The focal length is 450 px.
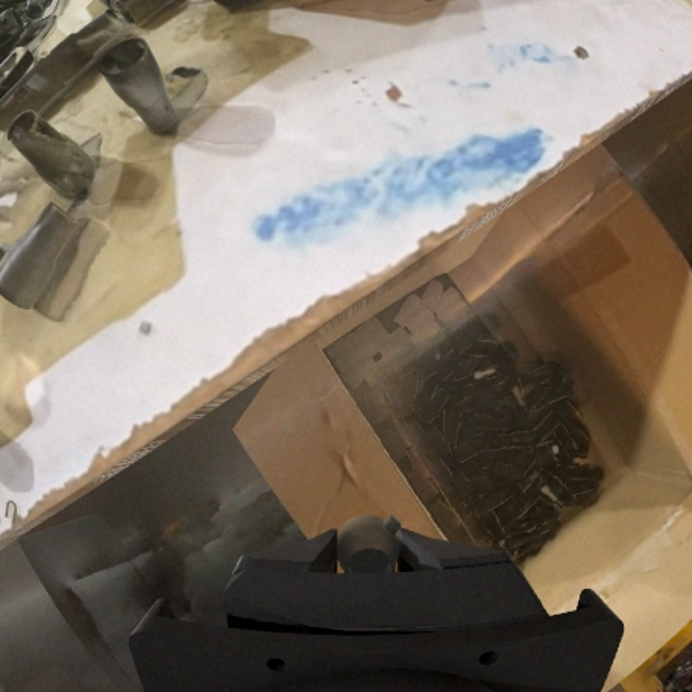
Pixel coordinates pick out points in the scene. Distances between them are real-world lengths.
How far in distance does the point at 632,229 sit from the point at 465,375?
0.302 meters

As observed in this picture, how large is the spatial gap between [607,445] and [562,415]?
0.310 ft

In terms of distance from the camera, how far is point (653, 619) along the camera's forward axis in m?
0.371

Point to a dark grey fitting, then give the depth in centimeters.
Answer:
[143,79], 14.3 centimeters

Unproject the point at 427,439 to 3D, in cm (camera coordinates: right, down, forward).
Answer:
(10.6, 12.4, 57.1)

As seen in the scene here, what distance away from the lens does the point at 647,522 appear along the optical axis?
42.4cm

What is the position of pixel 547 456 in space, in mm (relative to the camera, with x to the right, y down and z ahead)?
(278, 158, 566)

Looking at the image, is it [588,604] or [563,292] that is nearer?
[588,604]

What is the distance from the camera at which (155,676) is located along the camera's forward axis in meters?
0.071

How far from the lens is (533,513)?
1.863 ft

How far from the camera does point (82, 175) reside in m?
0.173

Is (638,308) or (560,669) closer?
(560,669)

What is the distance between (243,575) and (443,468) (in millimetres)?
500

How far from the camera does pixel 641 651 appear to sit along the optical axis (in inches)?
14.22

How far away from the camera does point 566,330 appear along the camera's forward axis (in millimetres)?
514

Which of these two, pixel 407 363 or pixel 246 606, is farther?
pixel 407 363

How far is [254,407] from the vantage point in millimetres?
417

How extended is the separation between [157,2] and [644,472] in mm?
721
